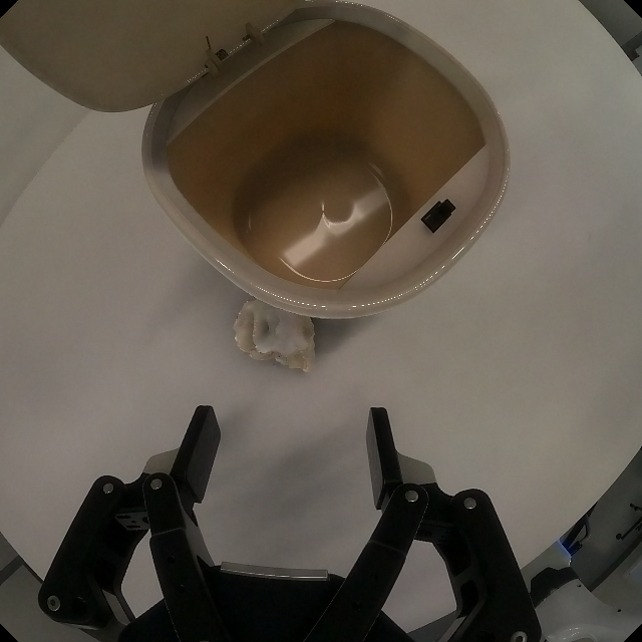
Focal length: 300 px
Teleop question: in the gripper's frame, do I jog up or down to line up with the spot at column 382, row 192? up
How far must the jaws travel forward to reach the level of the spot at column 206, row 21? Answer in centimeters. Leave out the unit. 0.7
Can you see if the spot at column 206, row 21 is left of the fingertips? Yep.
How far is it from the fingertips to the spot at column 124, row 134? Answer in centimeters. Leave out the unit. 29.3
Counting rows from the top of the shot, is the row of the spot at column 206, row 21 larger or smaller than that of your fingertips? Smaller.
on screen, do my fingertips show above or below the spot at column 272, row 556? Above.
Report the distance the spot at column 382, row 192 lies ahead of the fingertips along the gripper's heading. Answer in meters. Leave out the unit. 0.144
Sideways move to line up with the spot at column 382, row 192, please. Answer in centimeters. right by 6.1
